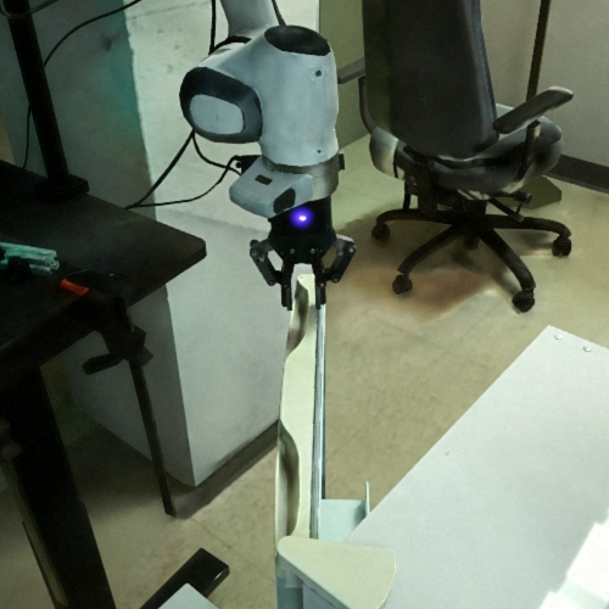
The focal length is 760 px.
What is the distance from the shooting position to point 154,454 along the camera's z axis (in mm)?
1091

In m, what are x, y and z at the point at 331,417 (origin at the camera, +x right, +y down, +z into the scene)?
(0.072, 0.300, 2.025)

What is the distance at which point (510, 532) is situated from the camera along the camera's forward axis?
715mm

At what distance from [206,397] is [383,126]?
36.74 inches

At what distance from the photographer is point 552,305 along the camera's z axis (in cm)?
242.0

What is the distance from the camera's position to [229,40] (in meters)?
0.872

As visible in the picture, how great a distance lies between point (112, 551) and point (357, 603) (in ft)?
3.881

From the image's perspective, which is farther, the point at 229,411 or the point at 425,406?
the point at 425,406

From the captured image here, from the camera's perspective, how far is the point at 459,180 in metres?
2.088

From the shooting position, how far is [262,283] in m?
1.714

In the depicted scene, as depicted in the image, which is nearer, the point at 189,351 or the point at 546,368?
the point at 546,368

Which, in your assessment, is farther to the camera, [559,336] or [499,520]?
[559,336]

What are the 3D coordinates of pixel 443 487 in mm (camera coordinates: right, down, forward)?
(138, 182, 759)

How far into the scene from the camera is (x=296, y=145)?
832 mm

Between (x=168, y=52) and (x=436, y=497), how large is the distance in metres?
0.873

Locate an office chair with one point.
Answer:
(452, 139)

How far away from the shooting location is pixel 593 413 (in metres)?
0.840

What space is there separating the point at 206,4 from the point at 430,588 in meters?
1.018
